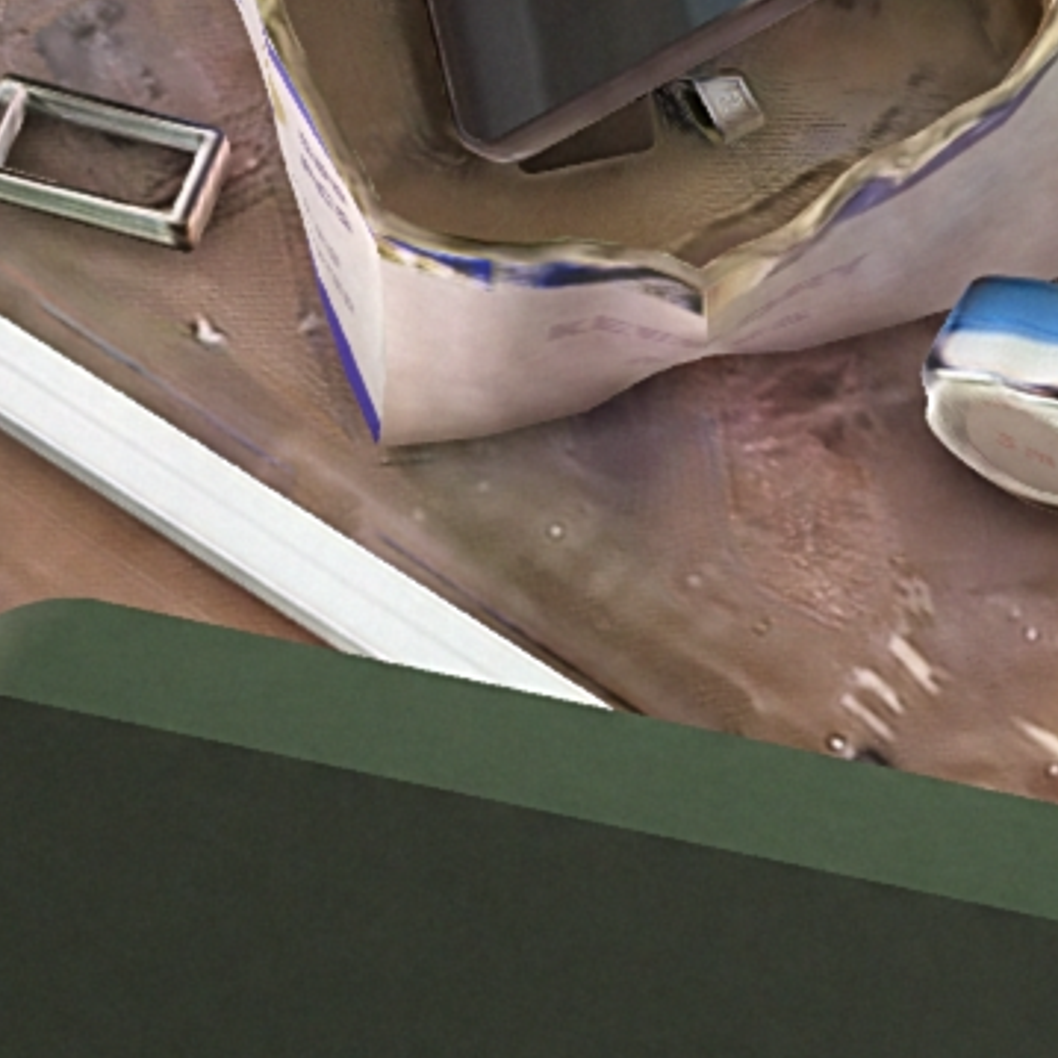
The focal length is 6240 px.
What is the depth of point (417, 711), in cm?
66.7
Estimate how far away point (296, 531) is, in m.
1.37
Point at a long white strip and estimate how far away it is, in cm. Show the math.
Location: (390, 602)
Opposite edges: (171, 539), (222, 459)
Size in pixels = sqrt((222 - 171)^2 + (539 - 459)^2) = 95 px
True size ≈ 2.1 cm
Distance = focal length * true size / size in pixels = 6240 * 2.1 / 95 = 137.9 cm
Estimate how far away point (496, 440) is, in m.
1.40
